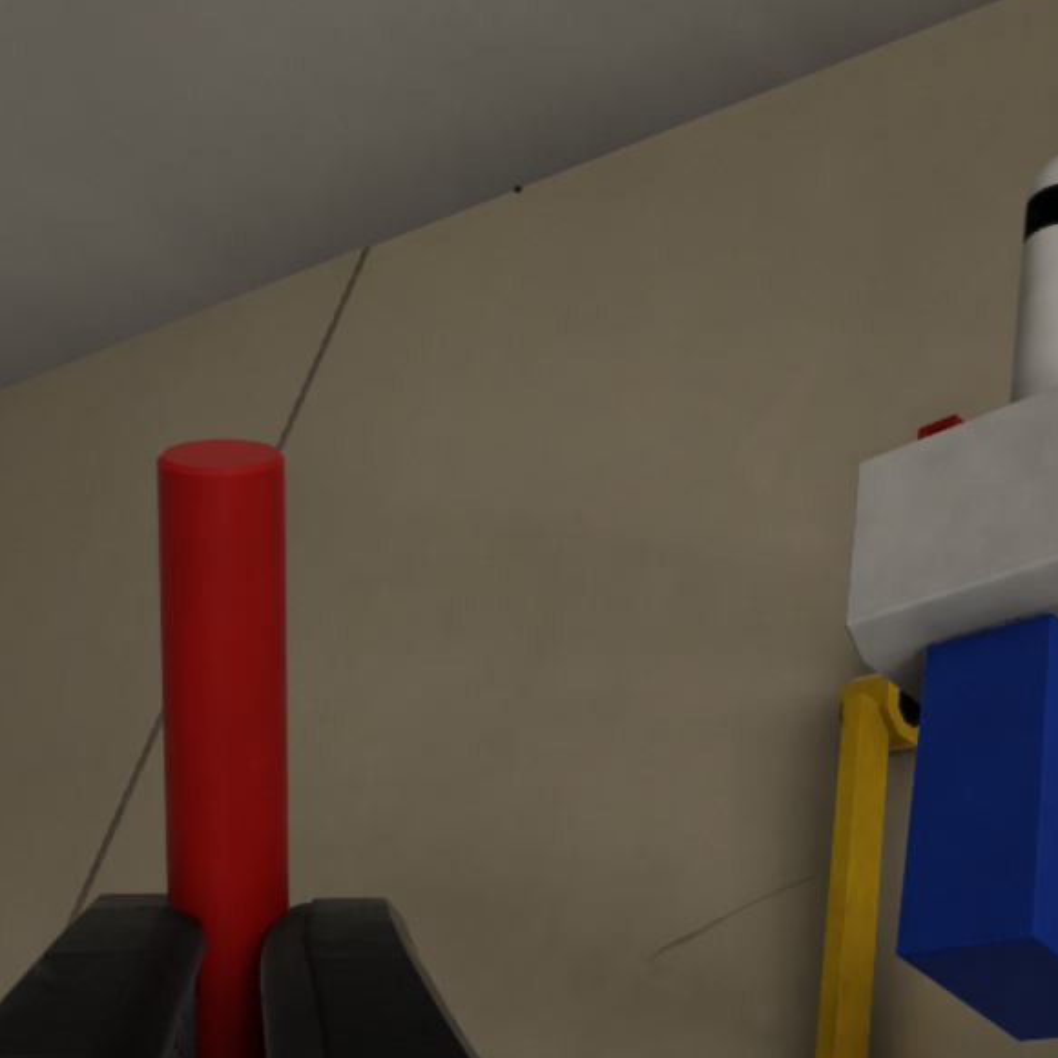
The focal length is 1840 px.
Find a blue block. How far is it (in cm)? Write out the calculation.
Location: (1011, 878)
Opposite edges: (1026, 1039), (1033, 616)
Apparent size = √((1033 − 1026)² + (1039 − 616)²) = 423 px
Real size ≈ 3.3 cm
Depth = focal length × real size / apparent size = 1840 × 3.3 / 423 = 14.4 cm
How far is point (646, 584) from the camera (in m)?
0.62
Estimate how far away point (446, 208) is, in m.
0.90
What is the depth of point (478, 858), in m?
0.60
